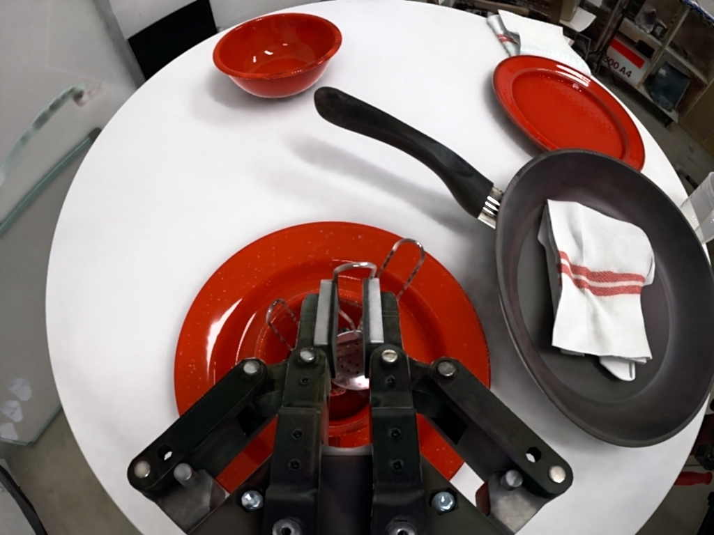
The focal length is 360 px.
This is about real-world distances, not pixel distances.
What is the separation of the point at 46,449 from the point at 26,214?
0.887 m

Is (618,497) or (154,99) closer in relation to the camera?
(618,497)

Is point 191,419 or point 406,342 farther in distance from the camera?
point 406,342

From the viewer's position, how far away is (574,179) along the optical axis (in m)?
0.353

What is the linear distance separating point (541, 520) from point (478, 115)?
18.12 inches

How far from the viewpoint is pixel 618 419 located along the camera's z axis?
256 mm

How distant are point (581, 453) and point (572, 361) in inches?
3.58

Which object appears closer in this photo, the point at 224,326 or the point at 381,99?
the point at 224,326

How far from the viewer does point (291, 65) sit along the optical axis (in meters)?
0.443

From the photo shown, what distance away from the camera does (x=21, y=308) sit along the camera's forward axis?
62.6 cm

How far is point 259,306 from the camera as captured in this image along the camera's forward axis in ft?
1.008

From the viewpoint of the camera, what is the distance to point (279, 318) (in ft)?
0.712

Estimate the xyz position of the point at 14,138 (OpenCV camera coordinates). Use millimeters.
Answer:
(-666, -250, 439)

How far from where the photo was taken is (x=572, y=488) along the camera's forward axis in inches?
9.68

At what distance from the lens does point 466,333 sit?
284mm

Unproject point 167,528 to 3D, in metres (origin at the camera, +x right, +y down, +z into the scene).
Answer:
(-0.164, 0.226, 0.223)

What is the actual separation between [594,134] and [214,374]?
0.558m
